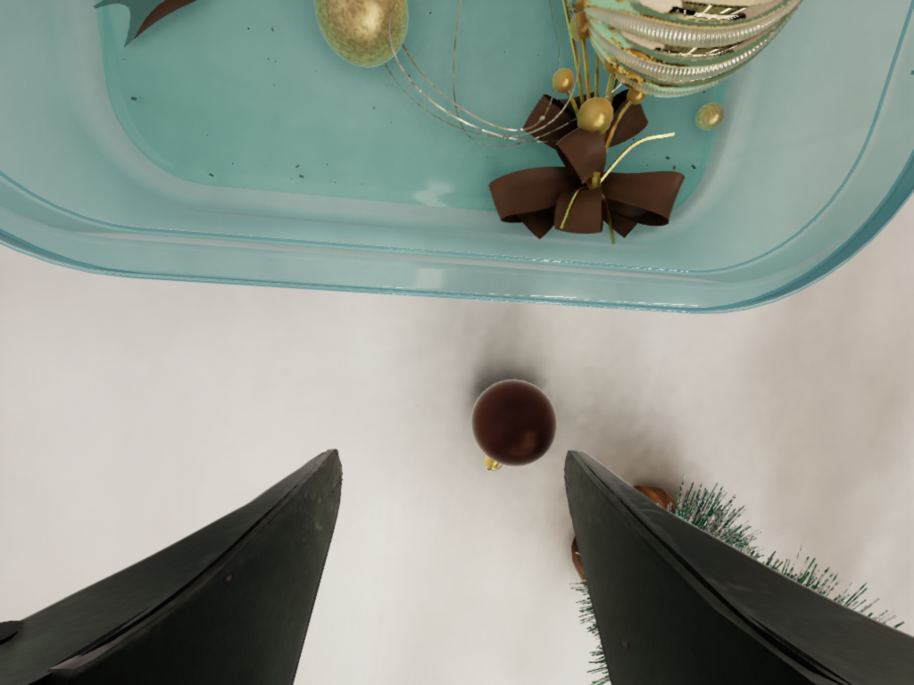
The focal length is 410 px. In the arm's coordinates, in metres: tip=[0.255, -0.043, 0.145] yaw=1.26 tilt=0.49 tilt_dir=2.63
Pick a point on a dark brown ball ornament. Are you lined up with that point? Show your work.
Dark brown ball ornament: pixel (510, 420)
Spot straight below the gripper: (429, 329)
Offset right in the image ≈ 0.039 m
Offset up in the image ≈ -0.039 m
Image right, in the arm's axes = (cos(yaw), sin(yaw)) = (cos(1.26), sin(1.26)) = (0.306, 0.952)
Image up, in the arm's axes = (-sin(yaw), cos(yaw)) = (-0.952, 0.306)
Move = offset right * image right + offset up * image up = 0.039 * (0.306, 0.952) + (-0.039) * (-0.952, 0.306) = (0.049, 0.025) m
New position = tip + move = (0.255, -0.043) + (0.049, 0.025) = (0.304, -0.018) m
Distance to move = sqrt(0.049^2 + 0.025^2) = 0.055 m
Lined up (within 0.02 m)? 0.055 >= 0.02, so no
